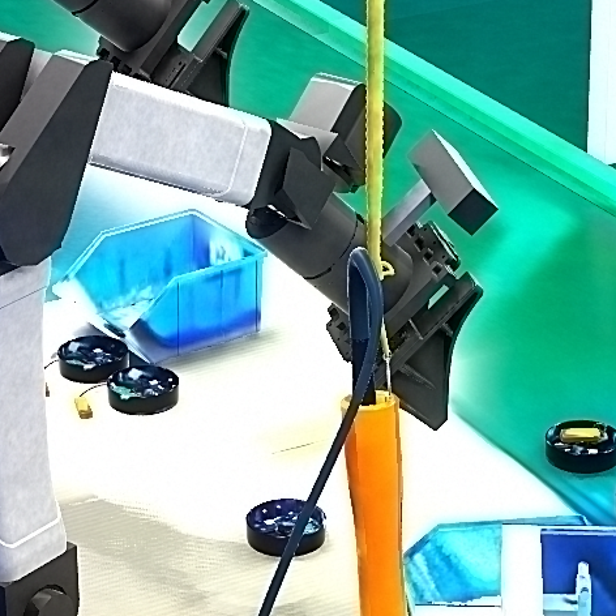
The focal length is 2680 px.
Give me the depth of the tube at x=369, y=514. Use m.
1.60 m.

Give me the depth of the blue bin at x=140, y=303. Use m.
2.25 m.

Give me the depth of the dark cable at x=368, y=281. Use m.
1.52 m.

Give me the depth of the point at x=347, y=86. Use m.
1.74 m.

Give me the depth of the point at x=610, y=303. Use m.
2.26 m.

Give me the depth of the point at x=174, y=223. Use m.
2.25 m.

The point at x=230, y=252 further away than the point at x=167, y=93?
Yep.

